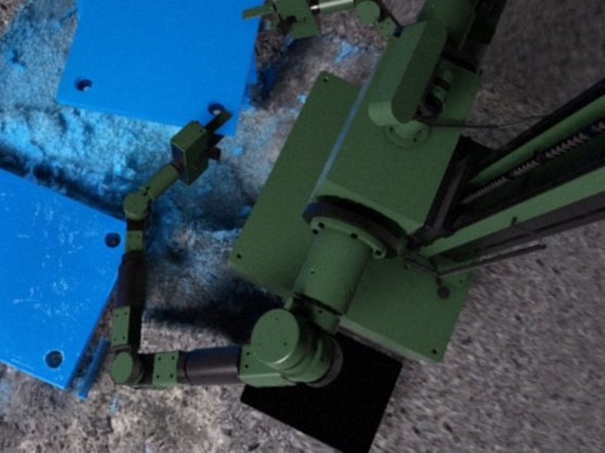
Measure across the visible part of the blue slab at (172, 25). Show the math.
Physical size ≈ 42.1 cm
Edge pixels: (82, 6), (254, 44)
Size in pixels = √((254 - 82)² + (44 - 6)²) = 176 px
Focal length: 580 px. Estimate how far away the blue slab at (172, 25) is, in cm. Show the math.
Depth = focal length × physical size / size in pixels = 580 × 42.1 / 176 = 138.7 cm
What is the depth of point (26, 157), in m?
1.511
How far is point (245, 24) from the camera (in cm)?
137.6
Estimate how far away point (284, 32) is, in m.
1.354
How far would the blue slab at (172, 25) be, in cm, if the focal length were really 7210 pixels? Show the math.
Depth = focal length × physical size / size in pixels = 7210 × 42.1 / 176 = 1724.7 cm
